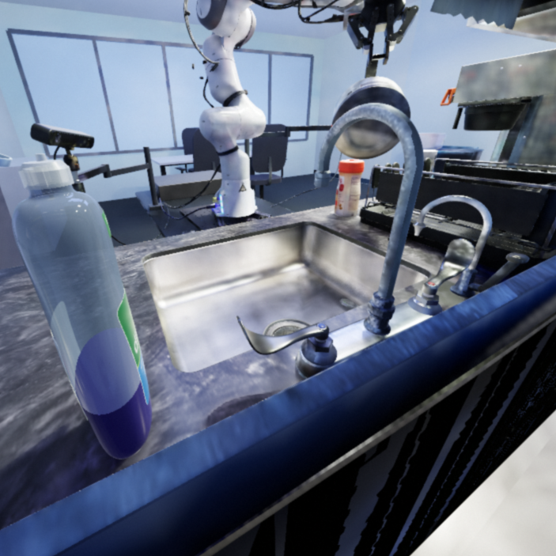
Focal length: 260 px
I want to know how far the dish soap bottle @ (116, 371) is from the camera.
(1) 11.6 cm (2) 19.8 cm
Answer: (2)
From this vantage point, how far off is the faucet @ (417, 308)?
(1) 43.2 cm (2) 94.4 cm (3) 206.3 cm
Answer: (1)
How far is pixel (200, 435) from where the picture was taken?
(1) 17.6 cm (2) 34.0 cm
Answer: (1)
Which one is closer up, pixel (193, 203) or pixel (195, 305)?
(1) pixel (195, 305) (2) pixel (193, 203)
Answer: (1)
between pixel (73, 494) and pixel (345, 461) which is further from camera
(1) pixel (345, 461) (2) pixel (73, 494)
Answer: (1)
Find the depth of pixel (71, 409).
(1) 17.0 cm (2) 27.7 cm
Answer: (2)
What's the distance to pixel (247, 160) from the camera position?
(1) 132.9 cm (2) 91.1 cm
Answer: (2)
